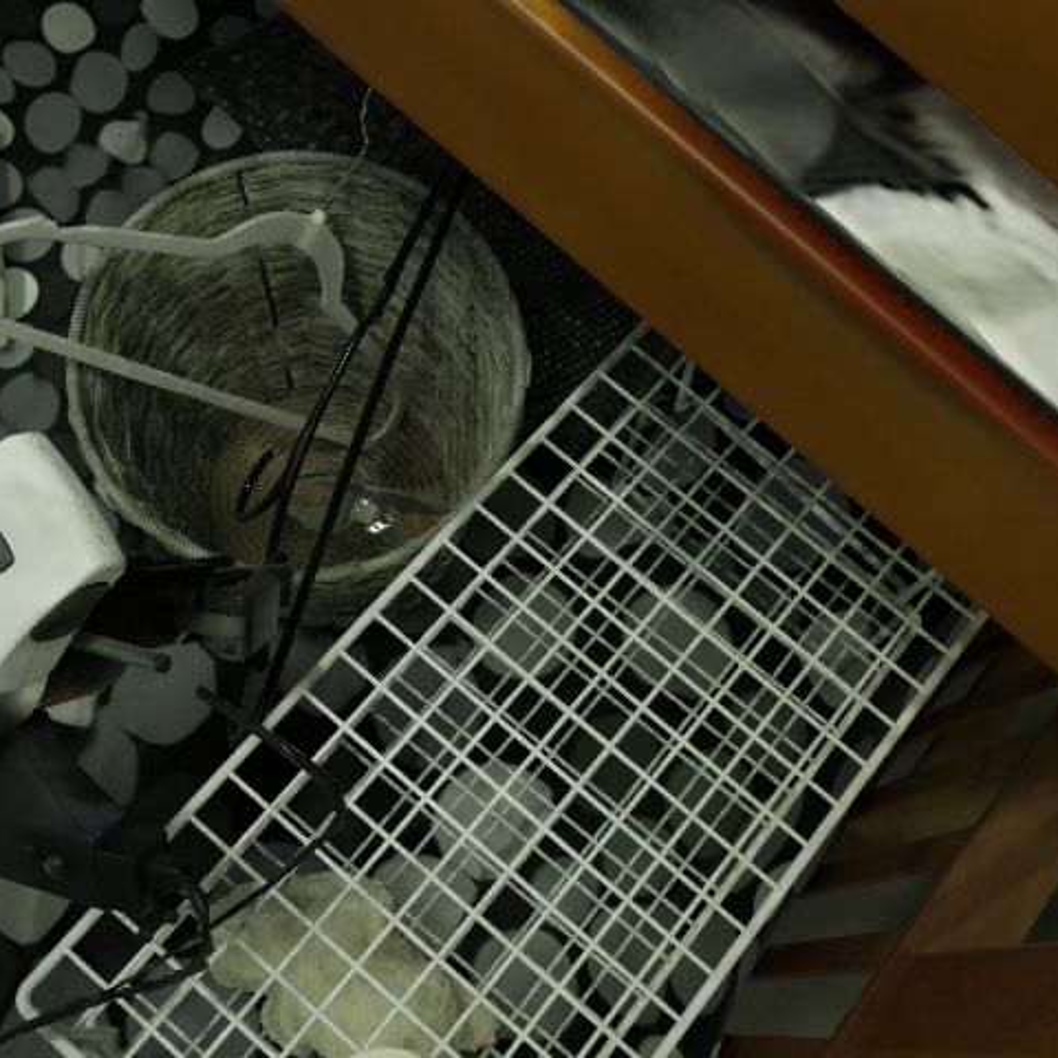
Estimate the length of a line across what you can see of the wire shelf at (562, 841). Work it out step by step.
Real size ≈ 25.1 cm
Edge pixels: (334, 645), (722, 978)
Size in the image = √((722 - 334)² + (978 - 645)²) = 511 px
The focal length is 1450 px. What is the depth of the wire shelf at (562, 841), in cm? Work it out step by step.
Depth = focal length · real size / size in the image = 1450 · 25.1 / 511 = 71.2 cm
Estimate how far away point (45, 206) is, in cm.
116.2
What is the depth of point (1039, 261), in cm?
37.5
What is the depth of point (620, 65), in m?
0.427
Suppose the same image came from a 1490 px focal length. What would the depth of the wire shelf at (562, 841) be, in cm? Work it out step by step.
Depth = focal length · real size / size in the image = 1490 · 25.1 / 511 = 73.2 cm
